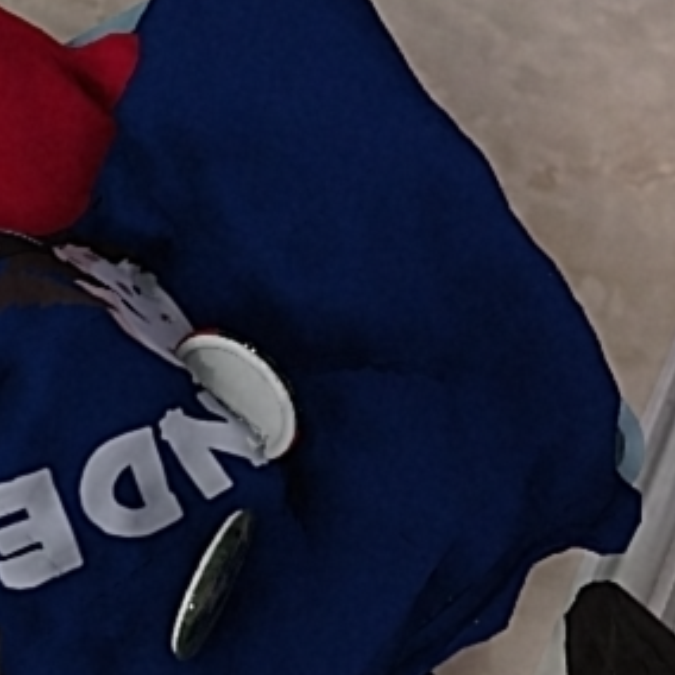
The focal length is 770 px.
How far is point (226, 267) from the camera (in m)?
0.243
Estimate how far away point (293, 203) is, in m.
0.239
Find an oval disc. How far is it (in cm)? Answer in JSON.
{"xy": [219, 355], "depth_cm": 21.4}
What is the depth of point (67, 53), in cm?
22.8
